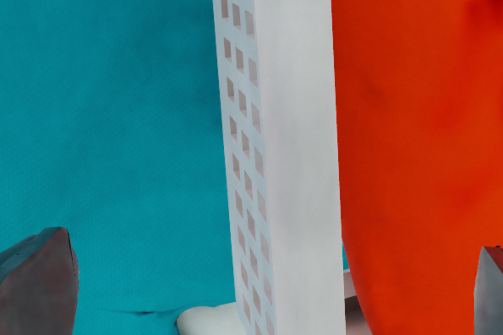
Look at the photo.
Query: Is point (374, 134) inside 8 centimeters of the manipulator's finger tips?
Result: No.
Query: My fingers vs point (317, 232): how far apart, left to right? (Unit: cm) Reply in plain English.
Result: 0.6 centimeters right.
Query: How far forward of the tool tip is point (317, 232), along the tool axis? (Unit: cm) Reply in plain English.
Result: About 2.5 centimeters.
